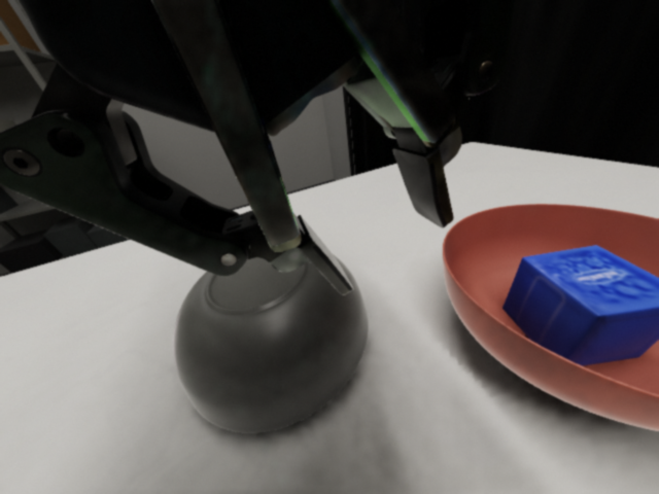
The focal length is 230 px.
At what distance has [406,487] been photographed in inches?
4.91

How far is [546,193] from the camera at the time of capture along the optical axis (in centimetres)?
35.4

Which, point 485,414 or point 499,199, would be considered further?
point 499,199

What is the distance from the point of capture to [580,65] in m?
0.532

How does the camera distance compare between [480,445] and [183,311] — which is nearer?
[480,445]

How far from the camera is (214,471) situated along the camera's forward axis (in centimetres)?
14.2

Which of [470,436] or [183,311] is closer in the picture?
[470,436]

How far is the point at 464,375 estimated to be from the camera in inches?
6.50

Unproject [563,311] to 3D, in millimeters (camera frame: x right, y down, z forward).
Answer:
(144, 39, 142)

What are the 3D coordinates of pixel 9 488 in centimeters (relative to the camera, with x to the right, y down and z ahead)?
(-20.7, 15.6, 15.0)

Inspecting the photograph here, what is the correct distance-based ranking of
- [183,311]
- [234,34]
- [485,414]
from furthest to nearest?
[183,311]
[485,414]
[234,34]

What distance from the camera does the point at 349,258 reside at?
294mm

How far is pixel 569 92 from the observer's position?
56.1 centimetres

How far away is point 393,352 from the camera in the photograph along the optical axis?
186 mm

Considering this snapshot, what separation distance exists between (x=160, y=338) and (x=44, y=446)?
91 mm

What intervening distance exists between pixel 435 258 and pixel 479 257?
0.165ft

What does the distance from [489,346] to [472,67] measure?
144 millimetres

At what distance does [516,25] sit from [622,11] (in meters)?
0.224

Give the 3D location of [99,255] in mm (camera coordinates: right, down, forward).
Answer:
(-403, 15, 405)

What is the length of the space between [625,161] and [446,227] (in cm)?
58.2

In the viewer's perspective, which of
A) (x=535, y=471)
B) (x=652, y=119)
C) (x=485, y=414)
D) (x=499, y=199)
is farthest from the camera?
(x=652, y=119)

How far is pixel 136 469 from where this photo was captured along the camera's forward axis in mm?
148

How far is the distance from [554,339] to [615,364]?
4.4 cm
